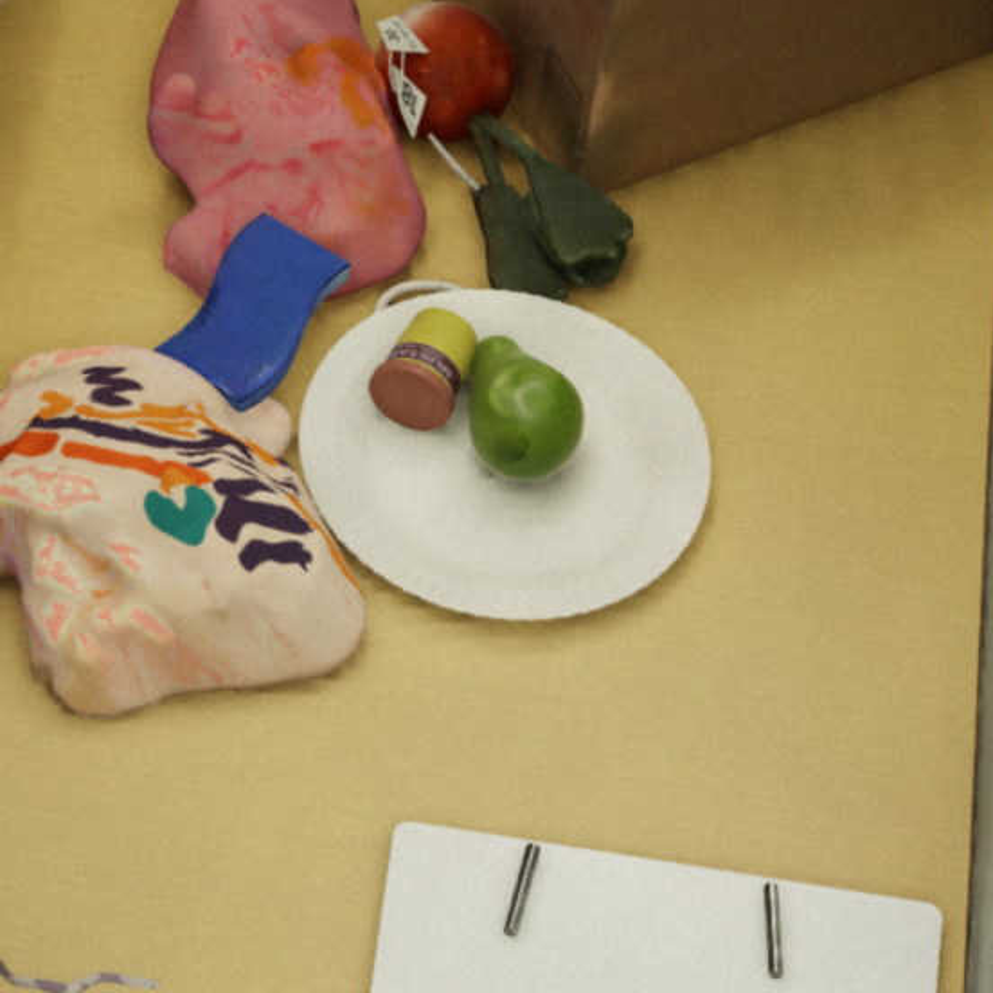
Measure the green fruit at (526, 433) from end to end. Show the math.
Real size ≈ 7.3 cm
Opposite edges: (526, 352), (526, 480)
Size in pixels = 480 - 352 = 128 px
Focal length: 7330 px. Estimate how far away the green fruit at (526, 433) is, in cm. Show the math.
Distance from the camera = focal length · real size / size in pixels = 7330 · 7.3 / 128 = 418.0 cm
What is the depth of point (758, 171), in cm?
424.7
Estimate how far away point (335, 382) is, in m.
4.083
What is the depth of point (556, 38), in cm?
414.8
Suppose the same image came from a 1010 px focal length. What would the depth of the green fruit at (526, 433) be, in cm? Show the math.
Distance from the camera = focal length · real size / size in pixels = 1010 · 7.3 / 128 = 57.6 cm
